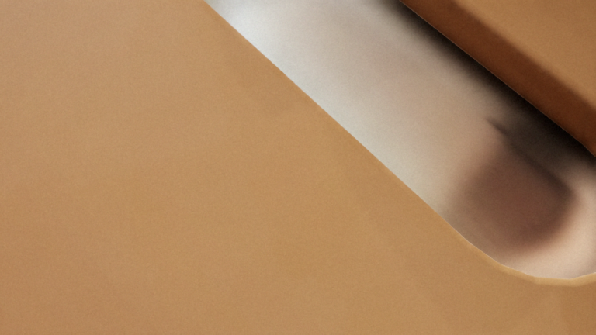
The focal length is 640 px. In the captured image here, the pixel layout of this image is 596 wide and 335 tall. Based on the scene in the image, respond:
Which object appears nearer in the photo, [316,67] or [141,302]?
[141,302]

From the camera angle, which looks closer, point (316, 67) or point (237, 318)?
point (237, 318)

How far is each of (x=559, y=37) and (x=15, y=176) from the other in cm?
7.0

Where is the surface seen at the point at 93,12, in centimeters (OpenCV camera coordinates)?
(-2.6, -2.0, 8.2)

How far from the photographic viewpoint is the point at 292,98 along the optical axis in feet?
0.254

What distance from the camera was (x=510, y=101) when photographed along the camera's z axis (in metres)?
0.089

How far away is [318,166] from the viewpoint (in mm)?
73

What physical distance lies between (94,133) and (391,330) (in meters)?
0.039

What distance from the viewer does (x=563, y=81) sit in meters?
0.082

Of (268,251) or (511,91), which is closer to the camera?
(268,251)

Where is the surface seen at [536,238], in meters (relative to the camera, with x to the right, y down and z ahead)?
(0.029, 0.009, 0.079)

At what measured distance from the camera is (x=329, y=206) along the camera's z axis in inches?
2.77

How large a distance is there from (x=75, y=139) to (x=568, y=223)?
0.060m

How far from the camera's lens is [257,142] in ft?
0.242

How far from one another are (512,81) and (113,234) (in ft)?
0.183

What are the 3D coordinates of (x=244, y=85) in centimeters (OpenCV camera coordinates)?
(-0.7, -1.0, 7.8)

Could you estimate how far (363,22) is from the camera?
9.5cm

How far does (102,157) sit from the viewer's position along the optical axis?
71 mm

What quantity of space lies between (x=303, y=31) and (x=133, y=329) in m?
0.050

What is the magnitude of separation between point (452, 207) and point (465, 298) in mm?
16

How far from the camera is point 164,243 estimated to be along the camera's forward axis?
67 mm
